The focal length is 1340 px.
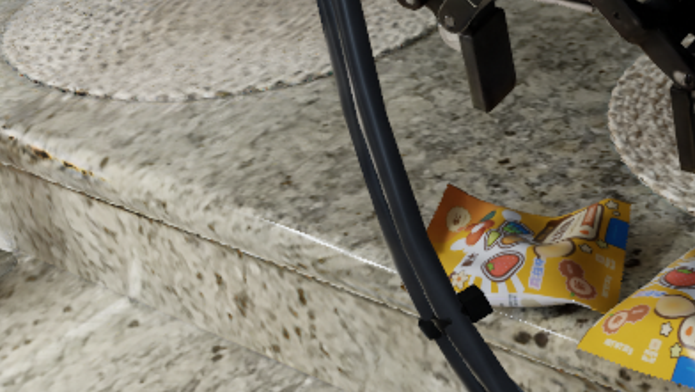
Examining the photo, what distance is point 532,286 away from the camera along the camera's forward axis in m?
0.67

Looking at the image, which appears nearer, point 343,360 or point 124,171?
point 343,360

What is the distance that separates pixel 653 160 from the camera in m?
0.79

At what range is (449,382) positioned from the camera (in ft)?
2.49

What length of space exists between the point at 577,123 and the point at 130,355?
0.33 m

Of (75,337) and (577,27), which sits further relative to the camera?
(577,27)

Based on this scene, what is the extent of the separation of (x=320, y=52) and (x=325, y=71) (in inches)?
1.49

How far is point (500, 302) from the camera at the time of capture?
679 millimetres

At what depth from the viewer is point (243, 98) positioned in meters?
0.96

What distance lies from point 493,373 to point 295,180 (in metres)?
0.59

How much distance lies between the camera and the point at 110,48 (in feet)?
3.49

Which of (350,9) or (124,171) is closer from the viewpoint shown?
(350,9)

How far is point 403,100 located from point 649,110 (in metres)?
0.17

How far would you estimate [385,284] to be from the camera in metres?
0.74

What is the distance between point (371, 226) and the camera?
0.77 m

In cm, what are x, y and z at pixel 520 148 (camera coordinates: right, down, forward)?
(10.8, -3.0, 83.9)

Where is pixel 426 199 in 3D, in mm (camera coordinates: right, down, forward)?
(47, 2, 794)

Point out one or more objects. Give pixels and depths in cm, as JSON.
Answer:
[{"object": "woven placemat", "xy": [261, 36], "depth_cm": 105.0}]
